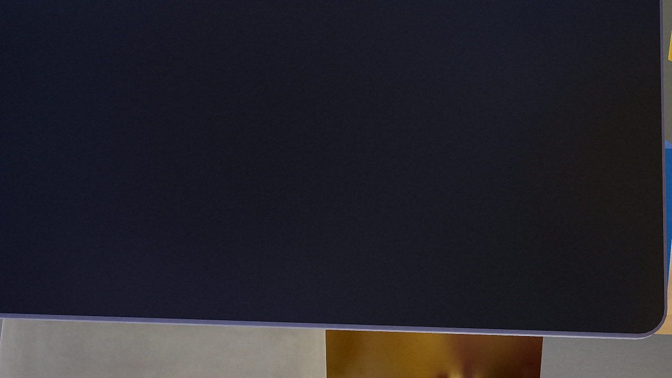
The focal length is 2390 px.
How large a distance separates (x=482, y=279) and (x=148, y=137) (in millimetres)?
138

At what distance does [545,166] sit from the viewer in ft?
3.042

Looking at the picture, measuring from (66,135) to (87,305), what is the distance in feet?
0.215

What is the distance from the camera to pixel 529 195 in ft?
3.031

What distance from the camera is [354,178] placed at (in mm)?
917

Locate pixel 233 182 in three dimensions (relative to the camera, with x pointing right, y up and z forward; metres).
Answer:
(-0.039, 0.002, 0.910)

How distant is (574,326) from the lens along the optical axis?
91.5 cm

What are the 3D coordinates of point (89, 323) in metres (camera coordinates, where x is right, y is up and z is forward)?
(-0.102, -0.055, 0.989)

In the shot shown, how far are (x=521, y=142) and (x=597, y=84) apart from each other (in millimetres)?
39

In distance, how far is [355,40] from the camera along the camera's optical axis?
928mm

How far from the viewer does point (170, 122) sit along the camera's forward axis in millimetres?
912

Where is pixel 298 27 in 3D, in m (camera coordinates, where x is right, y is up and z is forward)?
(-0.014, 0.063, 0.927)

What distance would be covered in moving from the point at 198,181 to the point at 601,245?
157mm

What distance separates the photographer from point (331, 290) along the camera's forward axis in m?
0.906

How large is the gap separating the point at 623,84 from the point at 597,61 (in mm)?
14

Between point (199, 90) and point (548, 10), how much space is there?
0.466 ft

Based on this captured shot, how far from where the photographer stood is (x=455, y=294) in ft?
2.992

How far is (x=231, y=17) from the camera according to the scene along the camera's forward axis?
924 mm
